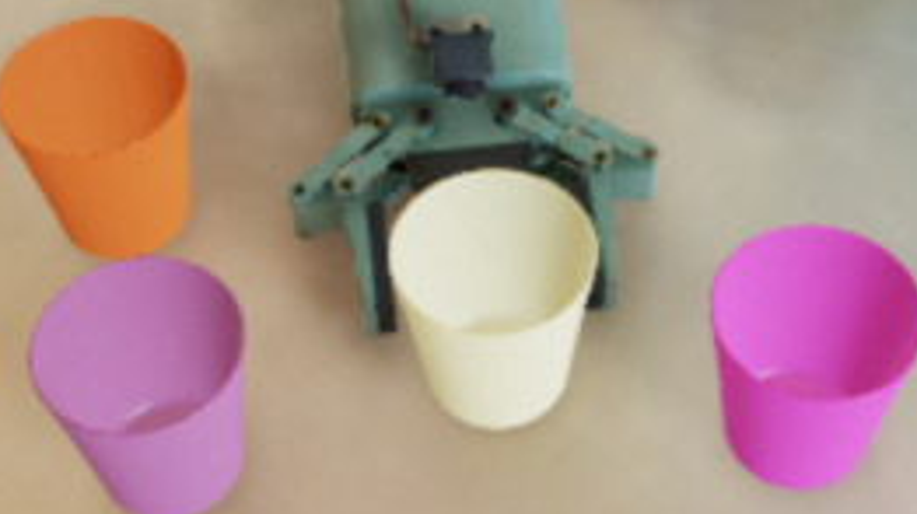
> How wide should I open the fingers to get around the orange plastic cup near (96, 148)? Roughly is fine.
7 centimetres.
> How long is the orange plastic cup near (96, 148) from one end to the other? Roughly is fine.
10 centimetres.
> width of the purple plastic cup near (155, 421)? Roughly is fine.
8 centimetres.
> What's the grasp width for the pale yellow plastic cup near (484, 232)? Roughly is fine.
7 centimetres.
